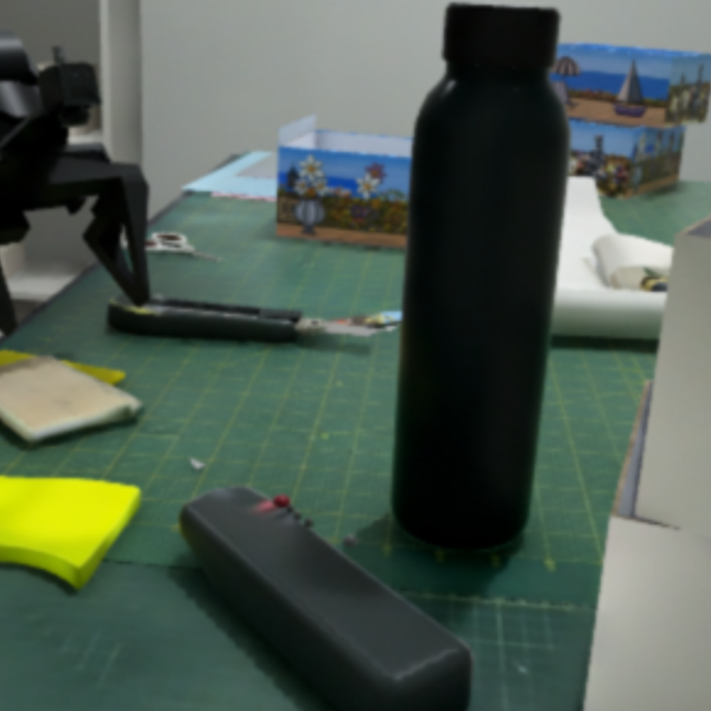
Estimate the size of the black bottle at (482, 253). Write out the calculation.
Real size ≈ 21.8 cm
Edges: (460, 551), (497, 66)
Size in the image = √((497 − 460)² + (551 − 66)²) = 486 px
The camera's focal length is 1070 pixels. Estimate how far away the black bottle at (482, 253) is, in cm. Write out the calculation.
Depth = focal length × real size / size in the image = 1070 × 21.8 / 486 = 48.0 cm
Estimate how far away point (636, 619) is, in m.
0.351
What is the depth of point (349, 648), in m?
0.380
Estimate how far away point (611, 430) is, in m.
0.656
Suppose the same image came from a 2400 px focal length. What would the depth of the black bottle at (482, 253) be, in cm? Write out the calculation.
Depth = focal length × real size / size in the image = 2400 × 21.8 / 486 = 107.7 cm
